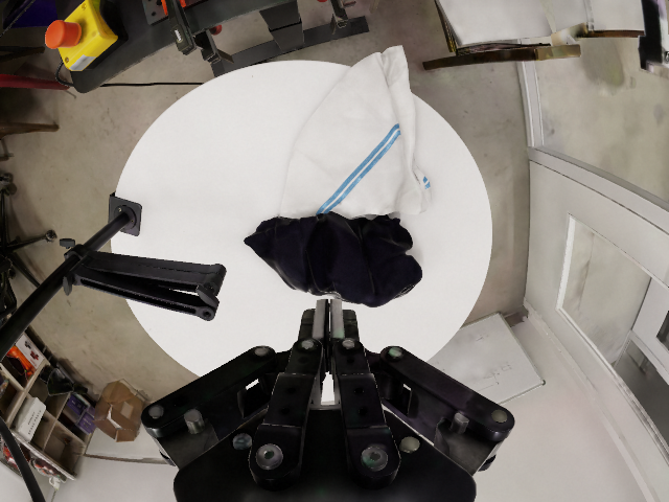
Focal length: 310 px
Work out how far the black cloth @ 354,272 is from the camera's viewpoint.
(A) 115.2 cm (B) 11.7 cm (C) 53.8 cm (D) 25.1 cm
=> (C)
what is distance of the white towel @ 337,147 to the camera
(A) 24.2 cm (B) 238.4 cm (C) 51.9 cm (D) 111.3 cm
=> (C)
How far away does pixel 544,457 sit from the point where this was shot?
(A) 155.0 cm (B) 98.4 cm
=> (B)
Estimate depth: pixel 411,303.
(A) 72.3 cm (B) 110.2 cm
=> (A)
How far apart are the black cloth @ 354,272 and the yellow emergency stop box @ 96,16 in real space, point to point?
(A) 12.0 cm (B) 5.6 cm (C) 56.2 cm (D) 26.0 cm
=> (C)
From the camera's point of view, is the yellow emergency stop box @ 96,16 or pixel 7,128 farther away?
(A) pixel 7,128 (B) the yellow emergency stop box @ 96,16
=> (A)
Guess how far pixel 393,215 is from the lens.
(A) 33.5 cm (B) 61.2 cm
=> (B)
